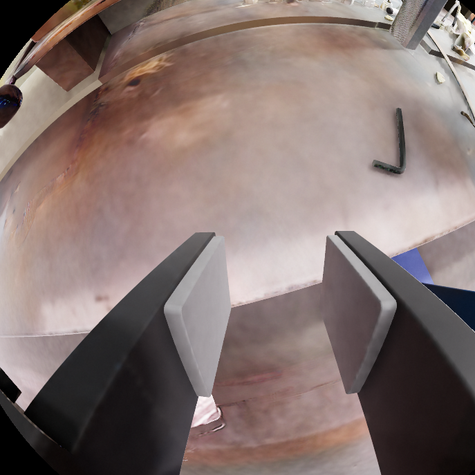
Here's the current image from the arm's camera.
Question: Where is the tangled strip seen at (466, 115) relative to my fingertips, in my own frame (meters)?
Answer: right by 0.268 meters / up by 0.142 meters / forward by 0.150 meters

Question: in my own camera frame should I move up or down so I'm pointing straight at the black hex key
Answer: up

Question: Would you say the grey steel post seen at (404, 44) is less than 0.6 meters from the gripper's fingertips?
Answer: yep

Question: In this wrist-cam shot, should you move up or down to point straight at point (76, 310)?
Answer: down

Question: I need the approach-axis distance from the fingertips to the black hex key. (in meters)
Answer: 0.107 meters

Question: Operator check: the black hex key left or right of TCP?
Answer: right

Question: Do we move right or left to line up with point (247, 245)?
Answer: left

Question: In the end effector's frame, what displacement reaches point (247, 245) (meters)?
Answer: left by 0.017 meters / down by 0.022 meters / forward by 0.088 meters

